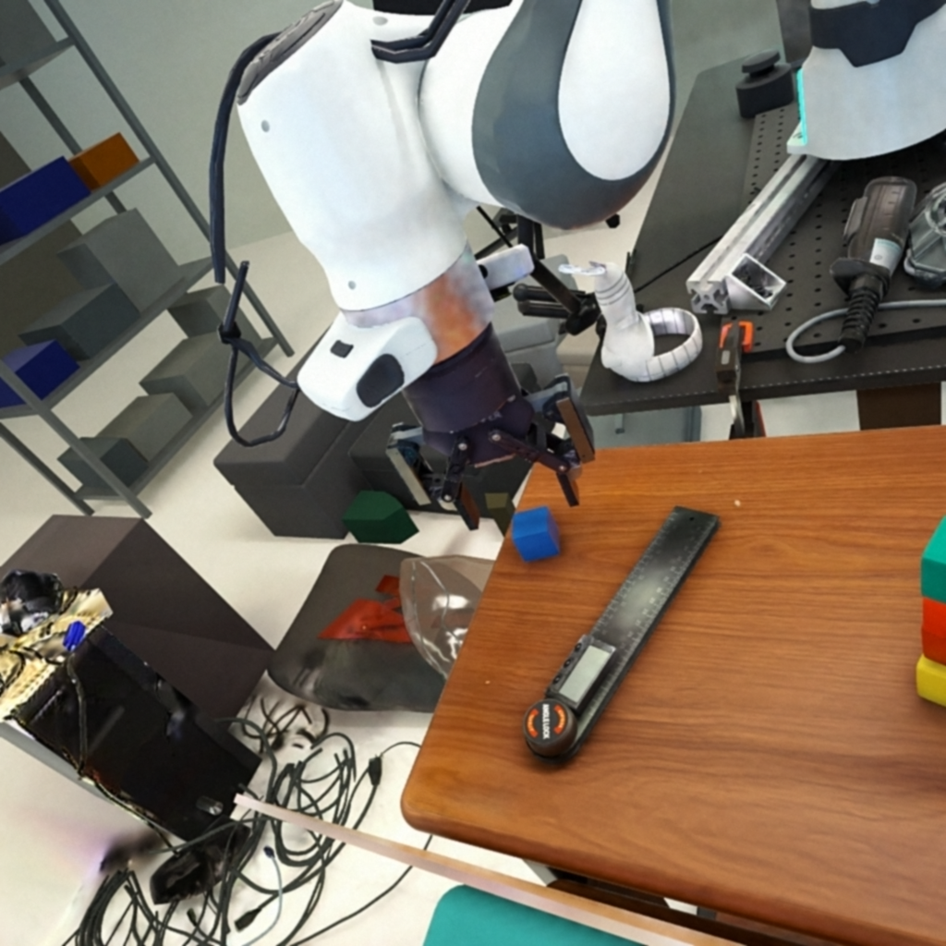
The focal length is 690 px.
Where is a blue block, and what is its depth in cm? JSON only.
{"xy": [539, 526], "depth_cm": 54.5}
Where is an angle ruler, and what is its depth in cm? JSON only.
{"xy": [645, 597], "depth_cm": 47.8}
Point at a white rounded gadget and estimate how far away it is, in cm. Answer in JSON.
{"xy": [630, 357], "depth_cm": 68.5}
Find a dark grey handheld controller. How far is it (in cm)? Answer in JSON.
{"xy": [874, 261], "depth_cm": 61.8}
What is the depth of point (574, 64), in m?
0.287
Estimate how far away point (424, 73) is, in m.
0.363
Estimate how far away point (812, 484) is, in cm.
50.4
